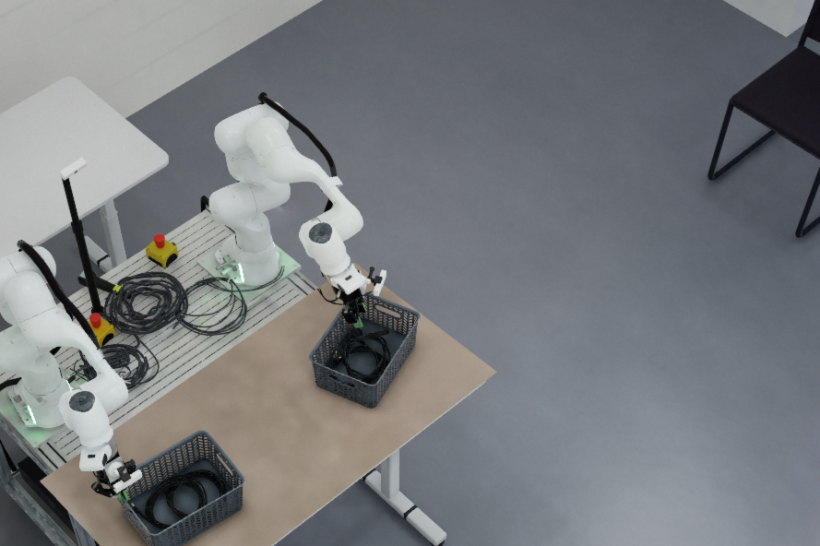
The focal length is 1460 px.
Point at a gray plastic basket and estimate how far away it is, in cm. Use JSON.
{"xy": [169, 540], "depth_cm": 392.7}
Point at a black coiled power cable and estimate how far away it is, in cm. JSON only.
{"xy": [339, 350], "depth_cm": 432.1}
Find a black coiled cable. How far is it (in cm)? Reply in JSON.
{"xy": [187, 483], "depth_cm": 405.6}
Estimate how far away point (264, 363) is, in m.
4.370
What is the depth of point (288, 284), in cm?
475.1
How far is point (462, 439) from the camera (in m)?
5.271
